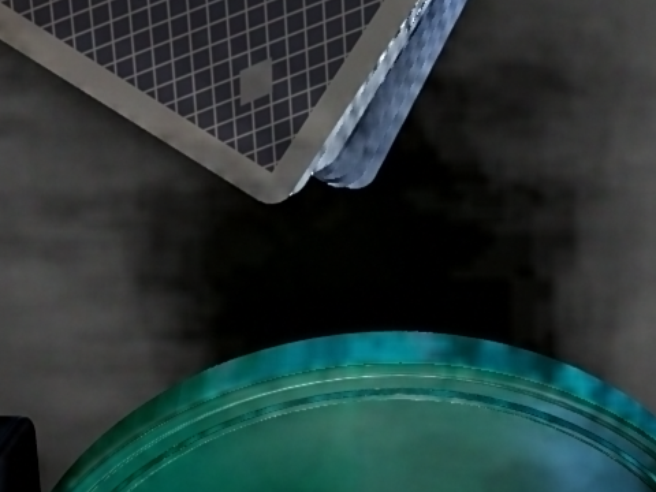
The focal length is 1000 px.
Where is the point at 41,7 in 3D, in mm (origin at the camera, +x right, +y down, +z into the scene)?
(-38, -32, 135)

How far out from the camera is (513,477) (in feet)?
0.341

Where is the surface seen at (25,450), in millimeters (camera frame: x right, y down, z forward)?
(-33, 22, 116)

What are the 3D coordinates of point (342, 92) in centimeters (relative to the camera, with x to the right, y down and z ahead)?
(0.2, -2.1, 13.6)

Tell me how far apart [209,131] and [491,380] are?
0.195ft

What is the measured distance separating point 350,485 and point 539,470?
0.063 feet

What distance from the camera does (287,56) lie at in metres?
0.135

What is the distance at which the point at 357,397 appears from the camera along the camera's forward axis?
0.325 feet

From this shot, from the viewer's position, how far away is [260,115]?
13.8 cm

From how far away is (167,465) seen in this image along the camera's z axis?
104 millimetres

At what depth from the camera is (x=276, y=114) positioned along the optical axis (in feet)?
0.451

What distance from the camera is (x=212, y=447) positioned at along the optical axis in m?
0.103

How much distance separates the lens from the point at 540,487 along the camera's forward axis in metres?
0.104

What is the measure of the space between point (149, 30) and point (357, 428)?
2.51 inches

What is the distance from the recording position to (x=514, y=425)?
0.333 feet
